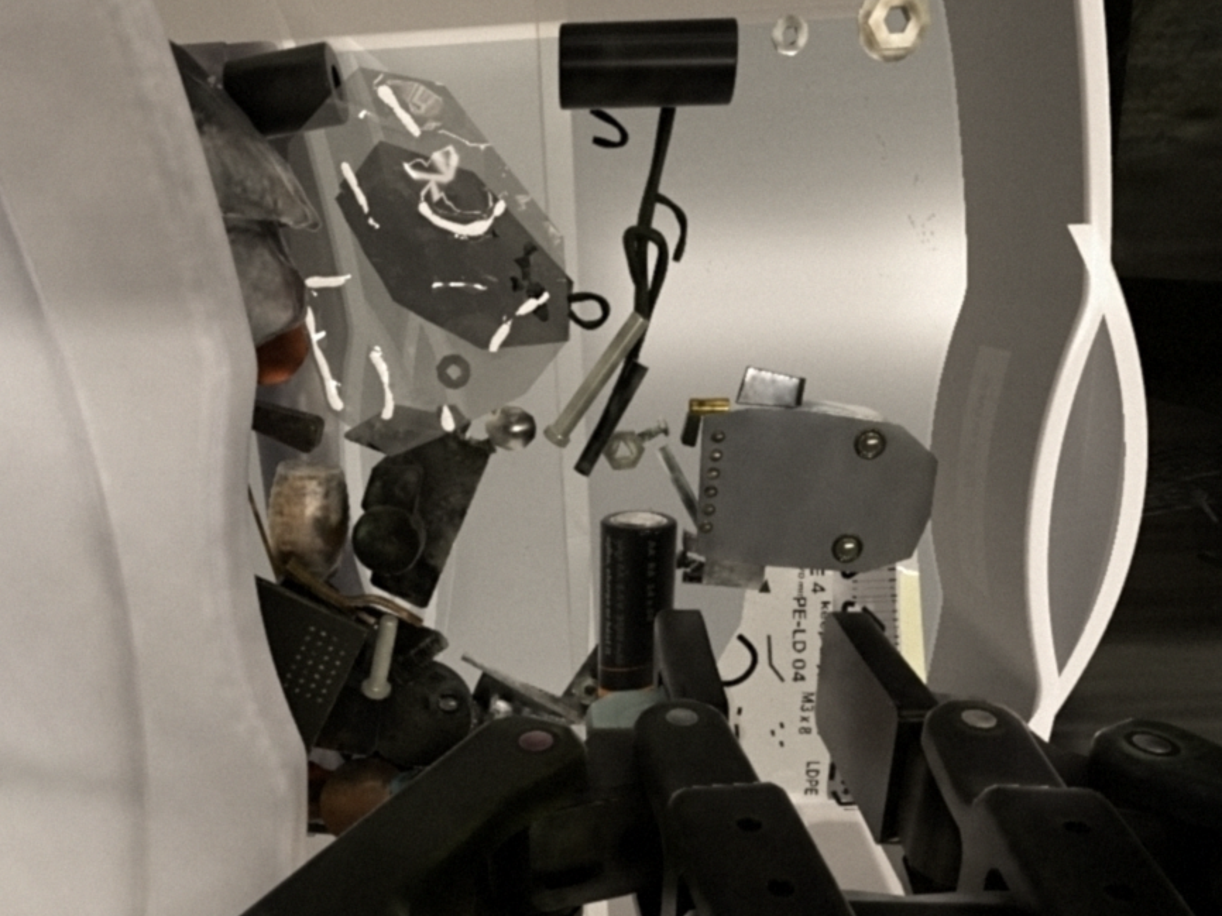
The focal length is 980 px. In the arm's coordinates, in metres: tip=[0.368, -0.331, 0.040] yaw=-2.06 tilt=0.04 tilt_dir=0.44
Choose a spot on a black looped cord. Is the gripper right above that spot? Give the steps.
Black looped cord: pixel (639, 233)
Going straight down, the gripper lands at: (742, 624)
Gap right in the picture ≈ -0.022 m
Gap up in the picture ≈ 0.069 m
Picture right, in the arm's axes = (cos(yaw), sin(yaw)) = (cos(-2.06), sin(-2.06)) = (-0.470, -0.883)
Picture up, in the arm's axes = (-sin(yaw), cos(yaw)) = (0.883, -0.470)
Move = gap right × picture right + gap up × picture up = -0.022 × (-0.470, -0.883) + 0.069 × (0.883, -0.470) = (0.071, -0.013) m
Goal = tip + move = (0.368, -0.331) + (0.071, -0.013) = (0.439, -0.344) m
Distance to move = √(0.071² + (-0.013)²) = 0.072 m
Lined up (within 0.02 m)? 0.072 ≥ 0.02, so no
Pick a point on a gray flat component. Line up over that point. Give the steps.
Gray flat component: pixel (778, 467)
Going straight down, the gripper lands at: (742, 624)
Gap right in the picture ≈ 0.002 m
Gap up in the picture ≈ 0.032 m
Picture right, in the arm's axes = (cos(yaw), sin(yaw)) = (cos(-2.06), sin(-2.06)) = (-0.470, -0.883)
Picture up, in the arm's axes = (-sin(yaw), cos(yaw)) = (0.883, -0.470)
Move = gap right × picture right + gap up × picture up = 0.002 × (-0.470, -0.883) + 0.032 × (0.883, -0.470) = (0.027, -0.017) m
Goal = tip + move = (0.368, -0.331) + (0.027, -0.017) = (0.395, -0.348) m
Distance to move = √(0.027² + (-0.017)²) = 0.032 m
Lined up already (within 0.02 m)? 0.032 ≥ 0.02, so no
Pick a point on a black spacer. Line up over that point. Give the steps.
Black spacer: pixel (676, 64)
Going straight down, the gripper lands at: (742, 624)
Gap right in the picture ≈ -0.018 m
Gap up in the picture ≈ 0.093 m
Picture right, in the arm's axes = (cos(yaw), sin(yaw)) = (cos(-2.06), sin(-2.06)) = (-0.470, -0.883)
Picture up, in the arm's axes = (-sin(yaw), cos(yaw)) = (0.883, -0.470)
Move = gap right × picture right + gap up × picture up = -0.018 × (-0.470, -0.883) + 0.093 × (0.883, -0.470) = (0.091, -0.028) m
Goal = tip + move = (0.368, -0.331) + (0.091, -0.028) = (0.459, -0.359) m
Distance to move = √(0.091² + (-0.028)²) = 0.095 m
Lined up already (within 0.02 m)? 0.095 ≥ 0.02, so no
